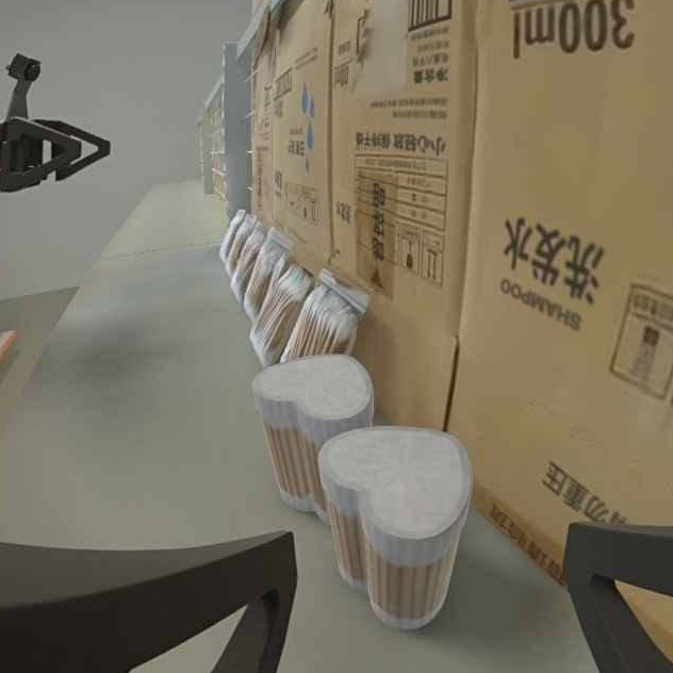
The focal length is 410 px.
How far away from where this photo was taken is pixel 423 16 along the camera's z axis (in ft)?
0.48

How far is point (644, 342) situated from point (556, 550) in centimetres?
10.2

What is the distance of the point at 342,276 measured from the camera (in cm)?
29.9

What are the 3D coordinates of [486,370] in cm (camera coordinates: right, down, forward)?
(6.4, 1.6, 16.7)

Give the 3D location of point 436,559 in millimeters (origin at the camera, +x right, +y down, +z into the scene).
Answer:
(28, 70, 110)

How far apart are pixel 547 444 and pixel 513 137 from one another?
0.12 meters

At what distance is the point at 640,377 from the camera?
9.8 cm

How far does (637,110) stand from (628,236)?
38 millimetres

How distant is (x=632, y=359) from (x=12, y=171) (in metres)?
0.45

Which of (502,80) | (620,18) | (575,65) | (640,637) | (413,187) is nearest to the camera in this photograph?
(640,637)

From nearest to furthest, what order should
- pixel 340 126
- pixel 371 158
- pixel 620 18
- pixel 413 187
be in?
pixel 620 18 → pixel 413 187 → pixel 371 158 → pixel 340 126

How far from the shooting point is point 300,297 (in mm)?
313

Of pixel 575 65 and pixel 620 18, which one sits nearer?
pixel 620 18

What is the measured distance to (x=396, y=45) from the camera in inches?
6.68

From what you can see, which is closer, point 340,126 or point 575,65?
point 575,65

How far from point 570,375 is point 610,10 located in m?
0.12

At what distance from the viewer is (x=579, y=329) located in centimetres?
11.7

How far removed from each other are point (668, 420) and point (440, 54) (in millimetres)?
171

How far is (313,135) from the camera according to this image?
0.30 metres

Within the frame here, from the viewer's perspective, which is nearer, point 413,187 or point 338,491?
point 338,491

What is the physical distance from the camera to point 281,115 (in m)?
0.39

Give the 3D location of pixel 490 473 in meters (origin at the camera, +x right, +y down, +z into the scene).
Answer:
(0.070, 0.067, 0.175)

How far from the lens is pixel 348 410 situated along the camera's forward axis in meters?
0.16
